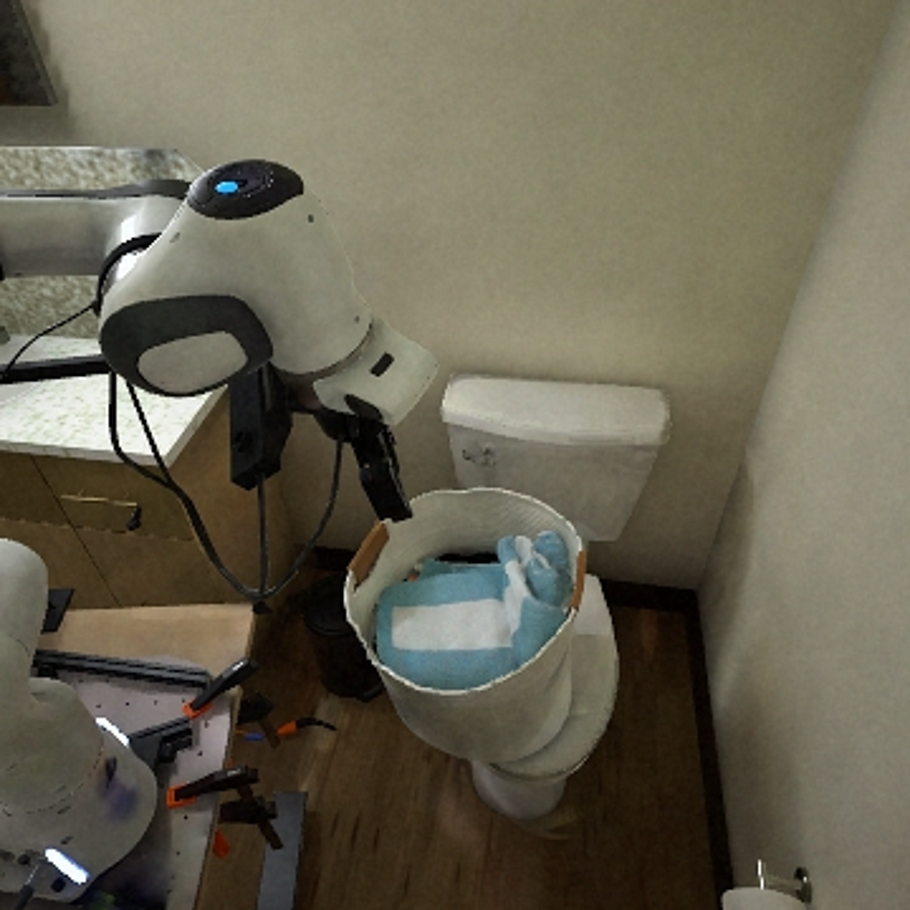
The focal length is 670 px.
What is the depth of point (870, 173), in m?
1.034
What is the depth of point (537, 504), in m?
1.237
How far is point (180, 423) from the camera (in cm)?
142.1
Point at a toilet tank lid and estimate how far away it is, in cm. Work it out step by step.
Pixel: (623, 405)
Edge pixels: (442, 403), (669, 421)
Size in pixels = √((669 - 442)² + (421 - 403)²) = 228 px
Real size ≈ 48.2 cm
Distance = focal length · real size / size in pixels = 670 · 48.2 / 228 = 141.6 cm
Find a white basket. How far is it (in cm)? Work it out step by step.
Pixel: (542, 686)
Edge pixels: (444, 750), (476, 488)
Size in pixels = √((476 - 444)² + (750 - 488)²) = 264 px
Real size ≈ 47.5 cm
Distance = focal length · real size / size in pixels = 670 · 47.5 / 264 = 120.5 cm
